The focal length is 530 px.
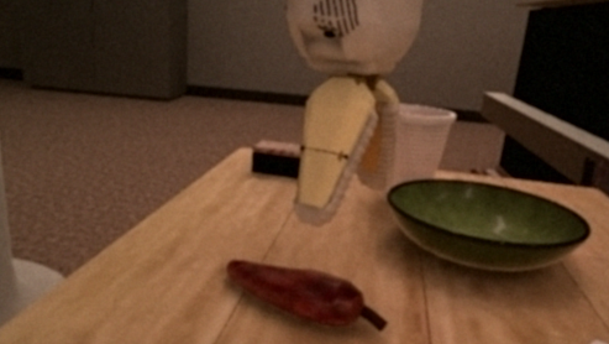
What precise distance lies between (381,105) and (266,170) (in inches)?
17.01

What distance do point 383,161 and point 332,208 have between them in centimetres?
8.6

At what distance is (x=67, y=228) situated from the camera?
1673mm

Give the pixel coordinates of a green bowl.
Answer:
[463, 207]

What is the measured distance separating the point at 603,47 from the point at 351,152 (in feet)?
5.550

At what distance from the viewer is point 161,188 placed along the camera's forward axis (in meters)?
2.132

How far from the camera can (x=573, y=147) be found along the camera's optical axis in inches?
59.91

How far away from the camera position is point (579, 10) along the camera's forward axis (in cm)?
194.3

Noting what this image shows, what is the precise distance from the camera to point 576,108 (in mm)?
1871

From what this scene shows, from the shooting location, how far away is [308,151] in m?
0.355

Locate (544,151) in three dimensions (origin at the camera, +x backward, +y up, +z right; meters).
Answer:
(-1.746, 0.066, 0.777)

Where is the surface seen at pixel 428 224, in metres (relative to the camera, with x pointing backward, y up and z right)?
(-0.503, -0.050, 0.117)

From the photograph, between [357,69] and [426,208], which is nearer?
[357,69]

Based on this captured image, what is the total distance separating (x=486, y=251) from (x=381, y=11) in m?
0.258

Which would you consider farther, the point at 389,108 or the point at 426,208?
the point at 426,208

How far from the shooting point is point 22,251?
1.488 m

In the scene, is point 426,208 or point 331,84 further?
point 426,208

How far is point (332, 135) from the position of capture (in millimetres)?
348

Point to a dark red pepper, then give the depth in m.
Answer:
(272, 282), 0.421 m
